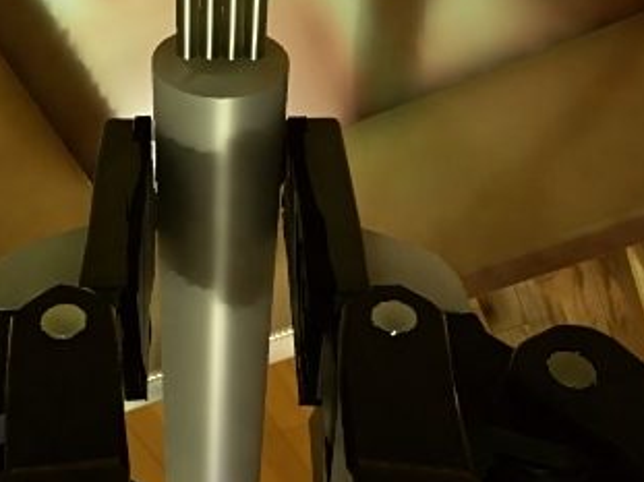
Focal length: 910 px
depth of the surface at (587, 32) 33.6 centimeters
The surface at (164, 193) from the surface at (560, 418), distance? 6.6 centimeters
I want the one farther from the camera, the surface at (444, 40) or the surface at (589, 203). The surface at (444, 40)
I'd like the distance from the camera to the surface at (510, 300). 149.3 centimeters
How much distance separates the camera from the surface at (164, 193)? 13.7 centimeters
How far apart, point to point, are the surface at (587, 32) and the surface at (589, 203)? 8.7 centimeters
